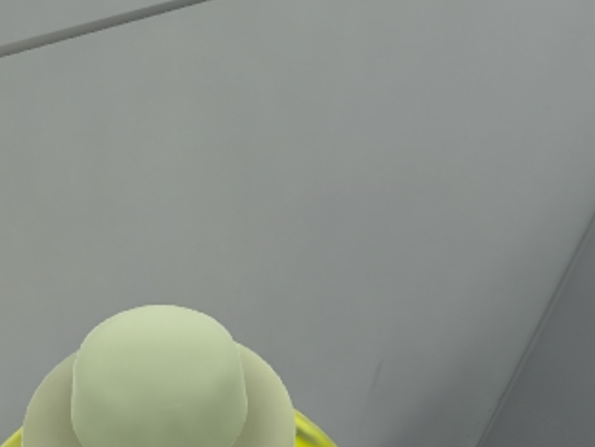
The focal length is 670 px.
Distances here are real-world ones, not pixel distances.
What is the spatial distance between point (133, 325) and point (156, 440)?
1.3cm

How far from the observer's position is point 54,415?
65 mm

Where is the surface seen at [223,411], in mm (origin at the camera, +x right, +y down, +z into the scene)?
(-7, 18, 60)

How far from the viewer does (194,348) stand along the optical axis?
0.207 ft

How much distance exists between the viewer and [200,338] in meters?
0.064

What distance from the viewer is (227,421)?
0.202ft

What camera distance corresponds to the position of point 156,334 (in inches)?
2.53

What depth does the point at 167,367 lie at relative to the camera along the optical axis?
0.061 m

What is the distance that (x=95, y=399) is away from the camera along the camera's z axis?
58 mm

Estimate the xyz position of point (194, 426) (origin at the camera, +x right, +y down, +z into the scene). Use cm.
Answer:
(-0.9, 1.9, 5.8)

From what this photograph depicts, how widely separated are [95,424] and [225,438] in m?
0.012

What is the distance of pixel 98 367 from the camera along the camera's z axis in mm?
60

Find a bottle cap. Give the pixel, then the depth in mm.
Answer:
(179,403), 57 mm
